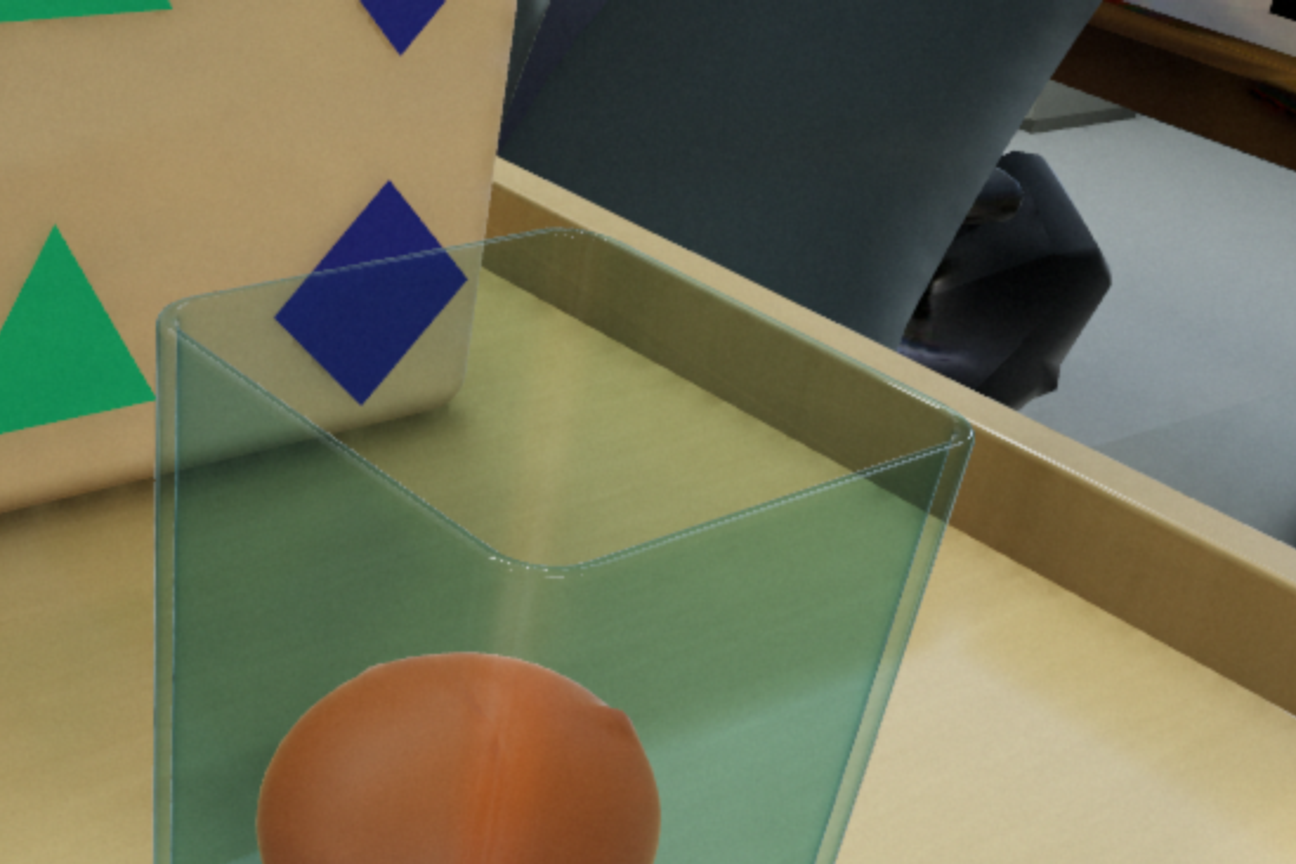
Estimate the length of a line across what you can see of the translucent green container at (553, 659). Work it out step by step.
Actual size: about 7.7 cm
Edge pixels: (153, 600), (847, 829)
Apparent size = sqrt((847 - 153)^2 + (829 - 600)^2) = 731 px
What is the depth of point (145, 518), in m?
0.296
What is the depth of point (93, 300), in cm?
27.5
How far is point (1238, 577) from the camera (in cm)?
28.3
